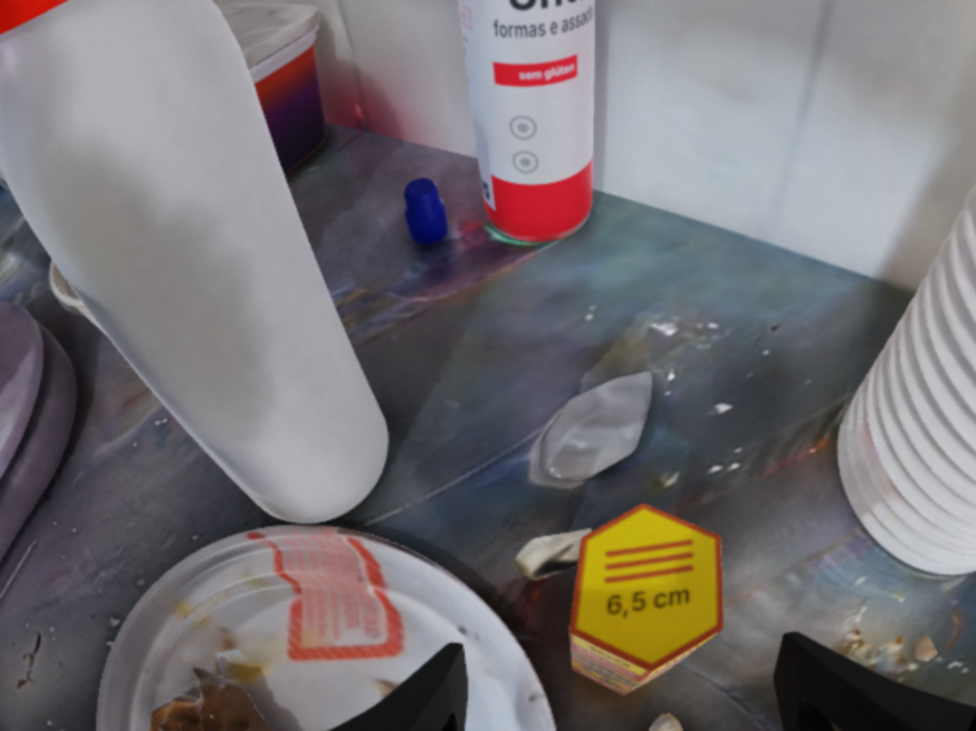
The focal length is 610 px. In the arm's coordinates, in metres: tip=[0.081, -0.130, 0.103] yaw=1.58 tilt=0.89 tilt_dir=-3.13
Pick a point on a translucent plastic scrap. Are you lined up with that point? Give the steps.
Translucent plastic scrap: pixel (584, 443)
Where the gripper would land, going straight down: (604, 697)
Error right in the image ≈ -0.005 m
Error up in the image ≈ 0.097 m
Image right, in the arm's axes = (cos(yaw), sin(yaw)) = (cos(1.58), sin(1.58)) = (-0.009, 1.000)
Image up, in the arm's axes = (-sin(yaw), cos(yaw)) = (-1.000, -0.009)
Move = error right × image right + error up × image up = -0.005 × (-0.009, 1.000) + 0.097 × (-1.000, -0.009) = (-0.097, -0.006) m
New position = tip + move = (0.081, -0.130) + (-0.097, -0.006) = (-0.016, -0.136) m
Length of the move = √((-0.097)² + (-0.006)²) = 0.097 m
Lined up (within 0.02 m)? 0.097 ≥ 0.02, so no
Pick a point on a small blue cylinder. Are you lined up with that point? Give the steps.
Small blue cylinder: pixel (428, 225)
Where the gripper would land, going straight down: (604, 697)
Error right in the image ≈ -0.084 m
Error up in the image ≈ 0.217 m
Image right, in the arm's axes = (cos(yaw), sin(yaw)) = (cos(1.58), sin(1.58)) = (-0.009, 1.000)
Image up, in the arm's axes = (-sin(yaw), cos(yaw)) = (-1.000, -0.009)
Move = error right × image right + error up × image up = -0.084 × (-0.009, 1.000) + 0.217 × (-1.000, -0.009) = (-0.216, -0.086) m
New position = tip + move = (0.081, -0.130) + (-0.216, -0.086) = (-0.135, -0.216) m
Length of the move = √((-0.216)² + (-0.086)²) = 0.232 m
Lined up (within 0.02 m)? 0.232 ≥ 0.02, so no
